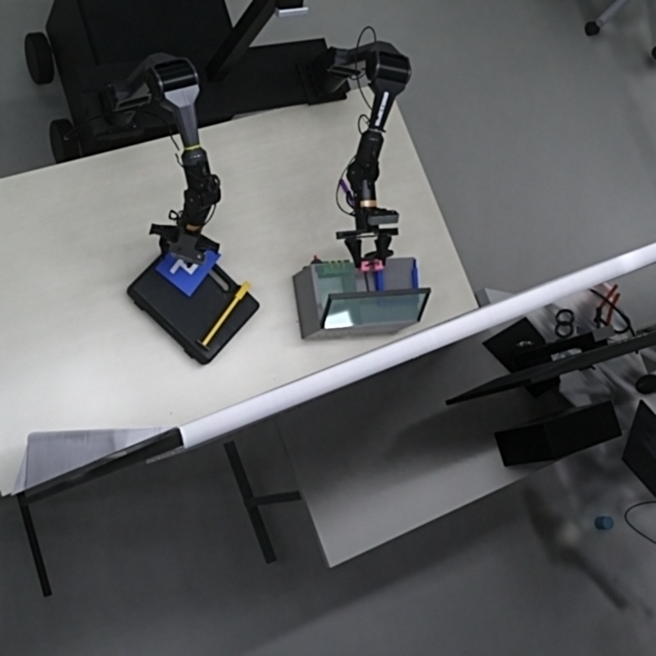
Distance from the grey open box at 341,289 to point 334,489? (in feet)
Answer: 1.7 ft
Distance from point 320,57 to point 325,544? (in feet)
Answer: 4.2 ft
Distance from point 272,377 to point 344,522? (in feet)
Answer: 1.4 ft
Distance from point 54,472 to point 223,232? (in feet)
Answer: 2.8 ft
